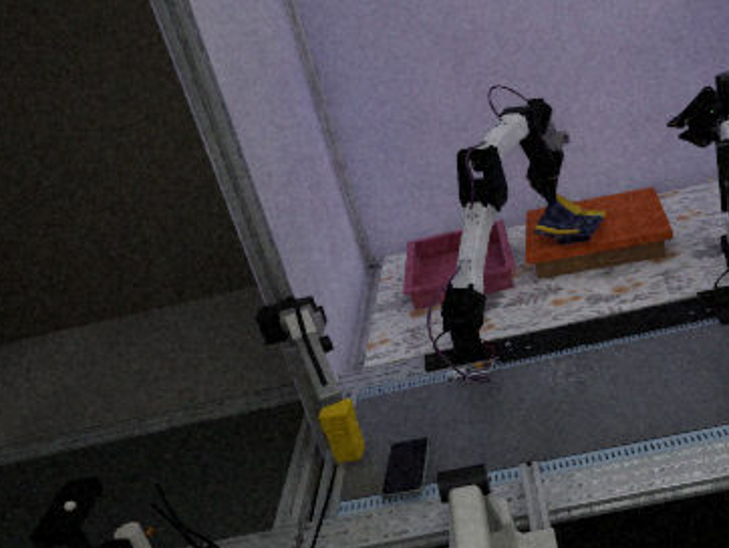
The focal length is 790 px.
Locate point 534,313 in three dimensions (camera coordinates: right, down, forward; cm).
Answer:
(39.8, 9.2, 182.0)

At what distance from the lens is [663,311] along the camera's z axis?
5.439 ft

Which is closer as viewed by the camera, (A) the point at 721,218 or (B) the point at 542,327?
(B) the point at 542,327

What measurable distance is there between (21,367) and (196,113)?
1.45 meters

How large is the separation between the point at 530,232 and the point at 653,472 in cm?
99.9

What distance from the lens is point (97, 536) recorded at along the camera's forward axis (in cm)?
147.9

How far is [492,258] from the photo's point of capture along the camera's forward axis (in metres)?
2.19

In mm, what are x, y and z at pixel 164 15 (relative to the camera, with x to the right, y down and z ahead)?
(-289, -377, 1257)

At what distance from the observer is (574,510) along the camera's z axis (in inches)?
46.83

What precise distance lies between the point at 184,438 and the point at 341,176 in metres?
0.96

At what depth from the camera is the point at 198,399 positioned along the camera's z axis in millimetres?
1898

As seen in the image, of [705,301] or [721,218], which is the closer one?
[705,301]

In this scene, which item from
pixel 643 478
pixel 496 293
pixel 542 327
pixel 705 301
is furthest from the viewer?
pixel 496 293

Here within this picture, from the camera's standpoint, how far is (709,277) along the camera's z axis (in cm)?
173.9

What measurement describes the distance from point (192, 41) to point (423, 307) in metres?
0.96

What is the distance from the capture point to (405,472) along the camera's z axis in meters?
1.36

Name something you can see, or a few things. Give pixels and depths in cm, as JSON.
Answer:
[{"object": "board", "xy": [617, 234], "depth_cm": 192.7}, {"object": "plaid cloth", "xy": [564, 214], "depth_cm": 204.0}, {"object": "phone", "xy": [407, 478], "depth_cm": 134.6}, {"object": "yellow box", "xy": [335, 422], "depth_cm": 143.0}]

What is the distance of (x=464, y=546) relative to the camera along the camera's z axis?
76.5cm
